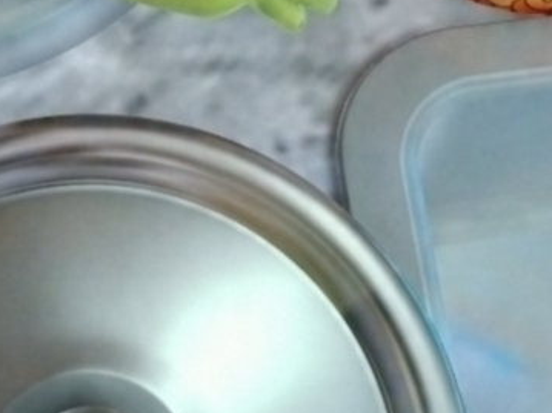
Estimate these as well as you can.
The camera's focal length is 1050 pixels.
depth check: the spot at pixel column 374, row 20 vs the spot at pixel column 191, row 138, which is farther
spot at pixel column 374, row 20
Where along the depth axis is the spot at pixel column 269, row 389, counting from the camera in mm?
134
What's the range from the camera to the spot at pixel column 60, row 126 in mm?
139
Tell me how far into the scene the spot at pixel column 17, row 145 sits, measured from the camera. (Unit: mm)
137
